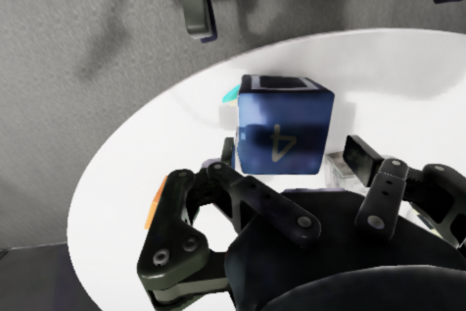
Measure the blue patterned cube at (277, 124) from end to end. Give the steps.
Real size ≈ 9.5 cm
Edges: (275, 175), (279, 75)
Apparent size = √((279 − 275)² + (175 − 75)²) = 100 px
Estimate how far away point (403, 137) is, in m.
0.264
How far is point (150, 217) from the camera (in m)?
0.263
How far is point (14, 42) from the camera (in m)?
0.878
